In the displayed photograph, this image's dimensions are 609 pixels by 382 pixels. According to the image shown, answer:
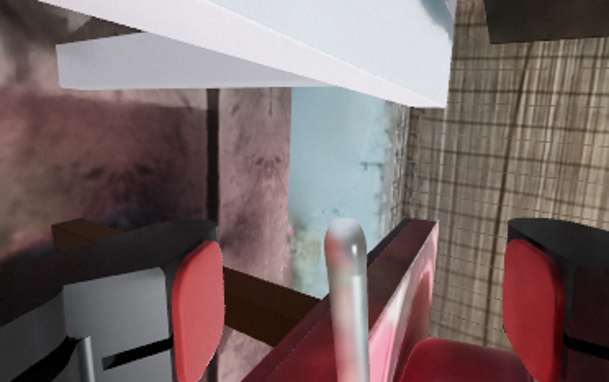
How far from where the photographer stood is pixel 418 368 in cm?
23.5

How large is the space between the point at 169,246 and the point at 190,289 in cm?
1.4

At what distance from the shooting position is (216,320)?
0.105 metres

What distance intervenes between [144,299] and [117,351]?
0.012m

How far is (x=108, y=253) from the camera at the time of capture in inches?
3.52

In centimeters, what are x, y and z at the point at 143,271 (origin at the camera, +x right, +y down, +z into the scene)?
(-3.4, 1.7, 7.6)

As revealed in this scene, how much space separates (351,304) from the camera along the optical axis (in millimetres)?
106

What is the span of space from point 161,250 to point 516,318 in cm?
10.3

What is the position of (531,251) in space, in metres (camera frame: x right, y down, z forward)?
(0.063, 0.016, 0.077)

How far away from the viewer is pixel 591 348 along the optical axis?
0.064 metres

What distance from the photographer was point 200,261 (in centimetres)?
9.2

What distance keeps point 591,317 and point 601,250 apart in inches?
0.75

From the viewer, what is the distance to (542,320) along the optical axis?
0.072 m

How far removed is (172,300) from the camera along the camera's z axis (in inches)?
3.19

